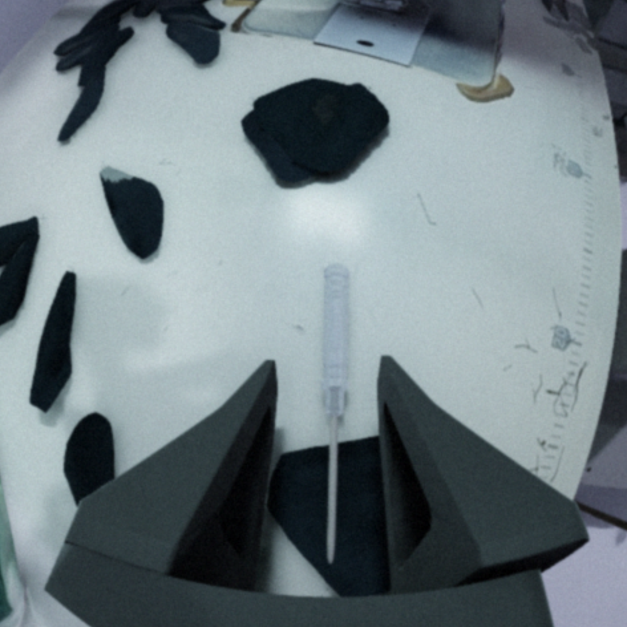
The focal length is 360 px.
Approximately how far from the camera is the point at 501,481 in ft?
0.16

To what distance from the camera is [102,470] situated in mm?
129

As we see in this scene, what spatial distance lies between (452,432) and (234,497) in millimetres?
63

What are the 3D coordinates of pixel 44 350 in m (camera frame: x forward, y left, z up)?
(0.140, 0.131, -0.022)

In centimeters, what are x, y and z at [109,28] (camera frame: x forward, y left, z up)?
(18.6, 16.8, 21.9)

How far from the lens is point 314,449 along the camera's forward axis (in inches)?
5.27

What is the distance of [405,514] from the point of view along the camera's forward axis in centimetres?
8.4

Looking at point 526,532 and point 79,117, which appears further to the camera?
point 79,117

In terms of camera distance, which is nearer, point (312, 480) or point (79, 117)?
point (312, 480)

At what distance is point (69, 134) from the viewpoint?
0.553 ft

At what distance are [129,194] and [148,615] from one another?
17.3 centimetres

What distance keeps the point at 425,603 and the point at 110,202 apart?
19.3 cm

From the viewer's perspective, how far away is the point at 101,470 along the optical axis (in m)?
0.13

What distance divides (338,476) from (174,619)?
105 millimetres

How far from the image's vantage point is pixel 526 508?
4.1cm

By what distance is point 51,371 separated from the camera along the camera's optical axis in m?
0.14

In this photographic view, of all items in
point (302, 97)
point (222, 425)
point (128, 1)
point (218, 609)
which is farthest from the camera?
point (128, 1)

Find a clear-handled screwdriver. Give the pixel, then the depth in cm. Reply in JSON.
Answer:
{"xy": [336, 327], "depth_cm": 13.4}
